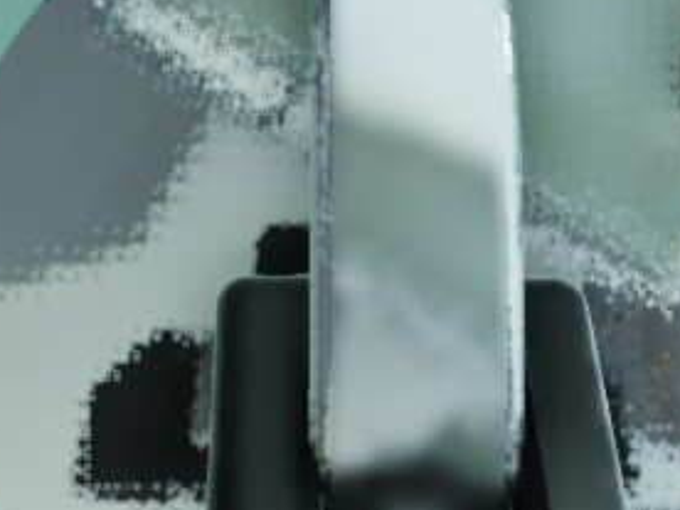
Seen from the camera, the point at (331, 50) lies at a depth of 10.2 cm.
Comparing how far the point at (114, 1) and the point at (469, 205) are from the camera, the nearer is the point at (469, 205).
The estimated depth of the point at (636, 198) from the camera is 13.6 cm.
The point at (331, 50) and the point at (545, 471) are 2.8 cm apart.
Measured from the camera, the point at (575, 452) is 10.3 cm away.
The point at (289, 442) has a depth from the camera of 10.3 cm.
The camera's distance to the point at (545, 471) comes out to 10.2 cm.
